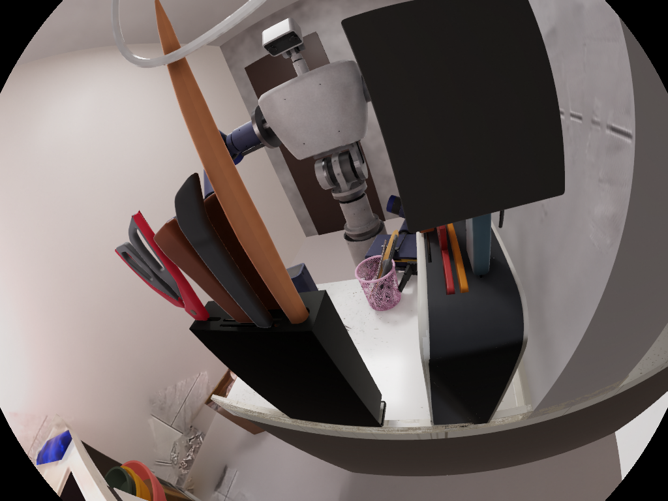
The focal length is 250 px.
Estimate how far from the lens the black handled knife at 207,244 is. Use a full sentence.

Looking through the camera, the black handled knife at 207,244 is about 15.0 cm away.

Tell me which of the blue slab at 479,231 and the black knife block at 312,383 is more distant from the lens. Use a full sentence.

Between the blue slab at 479,231 and the black knife block at 312,383, the more distant from the lens is the black knife block.

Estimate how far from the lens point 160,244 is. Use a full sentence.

From the lens, point 160,244 is about 17.1 cm away.

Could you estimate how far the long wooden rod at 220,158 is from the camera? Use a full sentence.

The distance from the camera to the long wooden rod at 220,158 is 12.7 cm.

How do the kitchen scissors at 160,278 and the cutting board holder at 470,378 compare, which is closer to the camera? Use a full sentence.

Looking at the kitchen scissors at 160,278 and the cutting board holder at 470,378, what sits nearer the lens is the cutting board holder.

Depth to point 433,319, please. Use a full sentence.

The distance from the camera to point 433,319 is 17.0 cm.

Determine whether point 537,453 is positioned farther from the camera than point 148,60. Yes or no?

Yes.

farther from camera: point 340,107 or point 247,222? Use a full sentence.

Between point 340,107 and point 247,222, the more distant from the lens is point 340,107.

